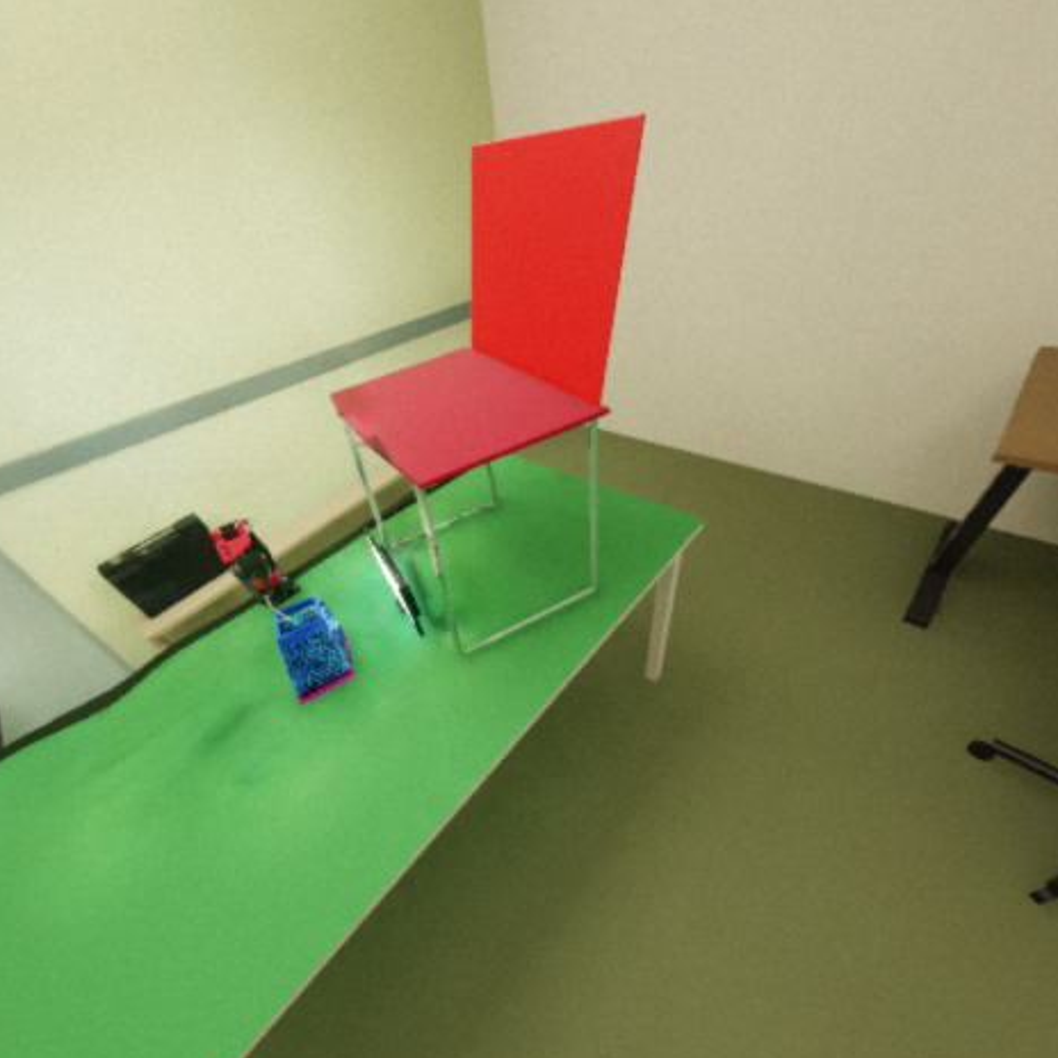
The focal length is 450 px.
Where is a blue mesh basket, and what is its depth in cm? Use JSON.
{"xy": [334, 671], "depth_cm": 99.1}
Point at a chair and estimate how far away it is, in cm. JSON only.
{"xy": [562, 315], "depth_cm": 78.1}
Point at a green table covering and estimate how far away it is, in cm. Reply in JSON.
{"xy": [87, 888], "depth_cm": 80.0}
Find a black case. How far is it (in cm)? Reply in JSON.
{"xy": [181, 555], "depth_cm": 196.3}
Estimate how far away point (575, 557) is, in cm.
116.9
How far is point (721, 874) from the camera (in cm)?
125.5
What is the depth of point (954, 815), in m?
1.258
